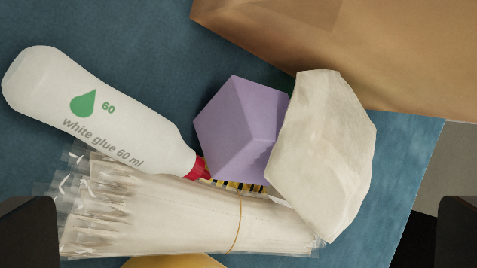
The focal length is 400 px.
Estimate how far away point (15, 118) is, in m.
0.222
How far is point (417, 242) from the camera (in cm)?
170.5
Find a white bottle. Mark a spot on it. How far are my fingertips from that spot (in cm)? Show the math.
Where the fingertips would meet: at (246, 227), depth ≈ 9.6 cm
White bottle: at (74, 100), depth ≈ 20.5 cm
Forward = object depth − fingertip depth = 20.5 − 9.6 = 10.9 cm
Right of the fingertips ≈ -8.9 cm
Down from the fingertips ≈ -3.9 cm
Distance = √(forward² + right² + down²) = √(10.9² + (-8.9)² + (-3.9)²) = 14.6 cm
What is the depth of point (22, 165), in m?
0.228
